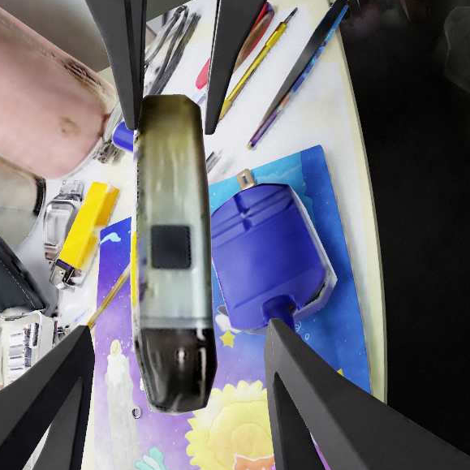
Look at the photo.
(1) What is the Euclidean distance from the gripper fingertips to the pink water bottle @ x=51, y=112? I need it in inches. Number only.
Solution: 8.5
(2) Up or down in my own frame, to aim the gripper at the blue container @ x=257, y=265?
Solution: down
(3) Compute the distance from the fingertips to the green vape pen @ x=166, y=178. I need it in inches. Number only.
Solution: 2.1
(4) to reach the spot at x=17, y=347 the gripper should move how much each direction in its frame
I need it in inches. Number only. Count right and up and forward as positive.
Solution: [-4.5, -4.7, +3.9]
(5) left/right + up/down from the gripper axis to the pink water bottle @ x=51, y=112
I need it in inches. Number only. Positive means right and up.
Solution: [-3.7, +0.7]
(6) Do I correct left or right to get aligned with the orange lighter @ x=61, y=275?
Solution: left
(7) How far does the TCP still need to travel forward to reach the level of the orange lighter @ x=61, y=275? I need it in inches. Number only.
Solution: 5.3
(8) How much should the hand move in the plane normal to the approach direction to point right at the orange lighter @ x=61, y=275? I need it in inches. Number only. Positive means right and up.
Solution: [-3.3, -3.2]
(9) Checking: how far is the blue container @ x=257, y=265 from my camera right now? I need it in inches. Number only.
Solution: 7.0
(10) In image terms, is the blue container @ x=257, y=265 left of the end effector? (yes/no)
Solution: No.
